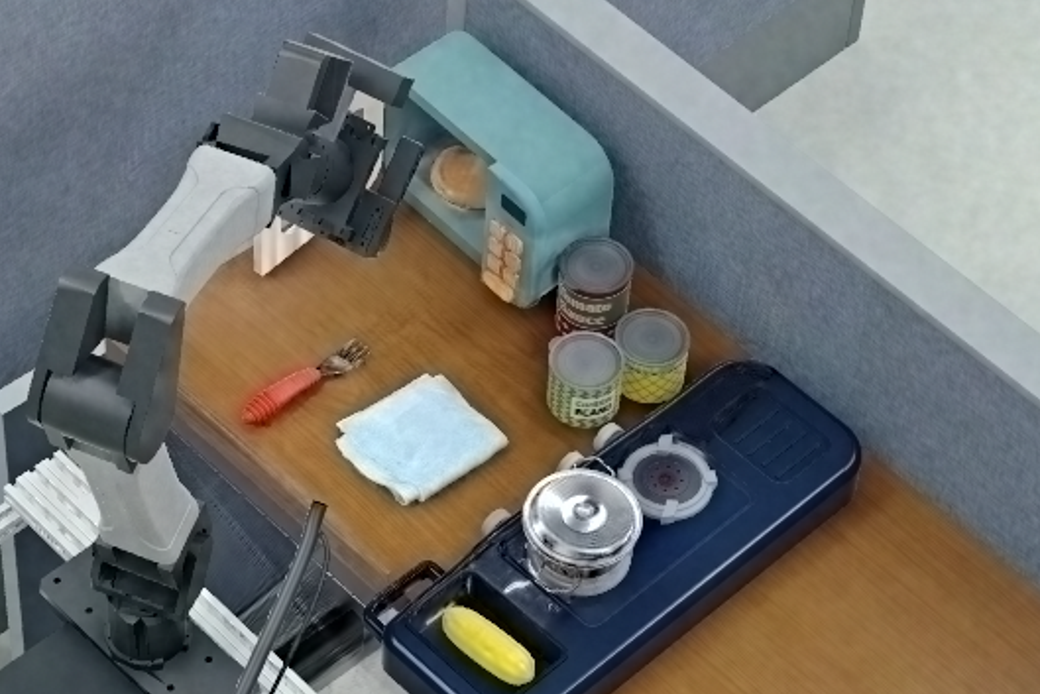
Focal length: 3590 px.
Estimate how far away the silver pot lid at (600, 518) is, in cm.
289.6
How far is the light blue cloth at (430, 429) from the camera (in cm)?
316.9
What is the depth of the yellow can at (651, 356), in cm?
309.4
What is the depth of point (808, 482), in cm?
297.6
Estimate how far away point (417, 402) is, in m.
3.060
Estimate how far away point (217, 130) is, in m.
2.717
